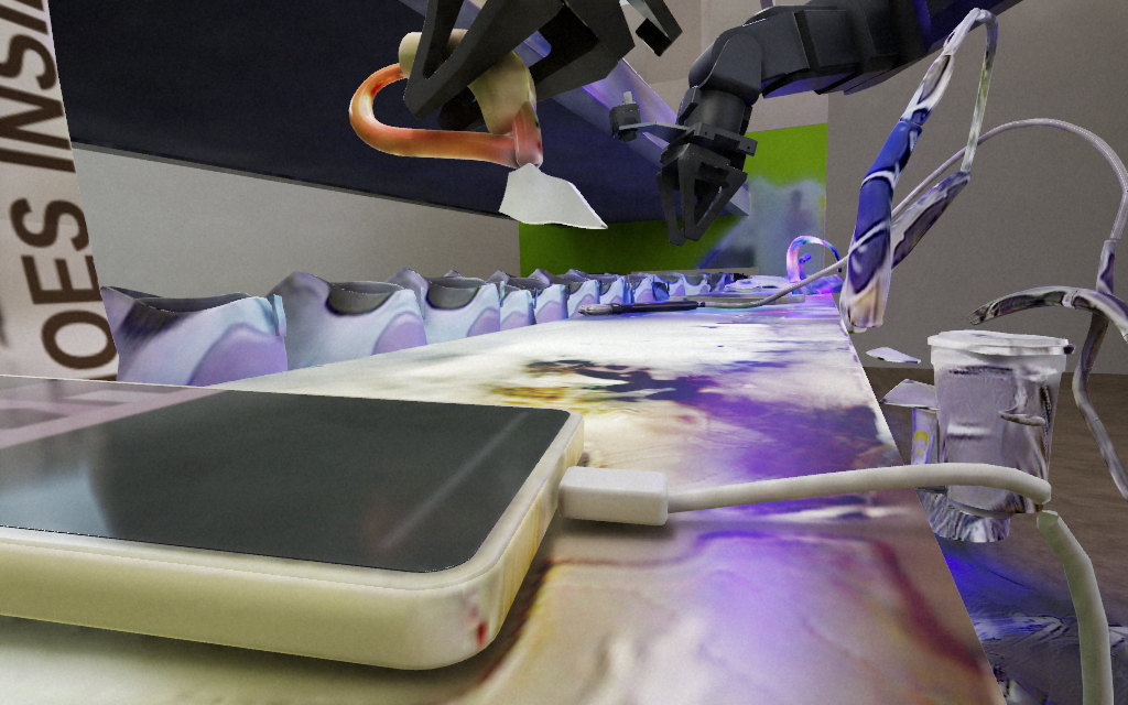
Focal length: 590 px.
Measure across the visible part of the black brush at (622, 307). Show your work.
Actual span ≈ 13.9 cm
Opposite edges: (577, 310), (704, 304)
Apparent span = √((704 − 577)² + (310 − 304)²) = 127 px
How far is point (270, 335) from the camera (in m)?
0.36
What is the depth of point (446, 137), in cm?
25.0
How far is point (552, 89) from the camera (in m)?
0.25
